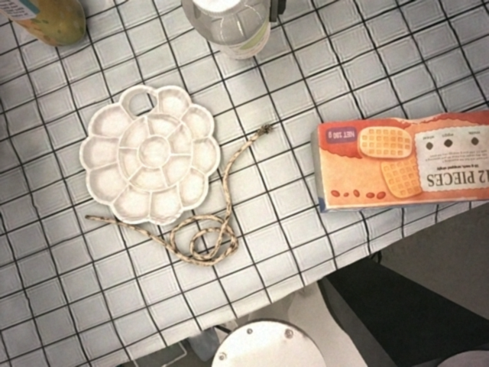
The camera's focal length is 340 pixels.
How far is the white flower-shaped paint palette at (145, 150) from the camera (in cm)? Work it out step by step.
True size ≈ 18.0 cm
Endpoints: (99, 109), (203, 200)
Size in the image = √((203 − 99)² + (200 − 109)²) = 138 px
Distance = focal length × true size ÷ size in the image = 340 × 18.0 ÷ 138 = 44.3 cm
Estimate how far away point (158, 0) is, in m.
0.455
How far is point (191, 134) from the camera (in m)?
0.431
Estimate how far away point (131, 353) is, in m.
0.435
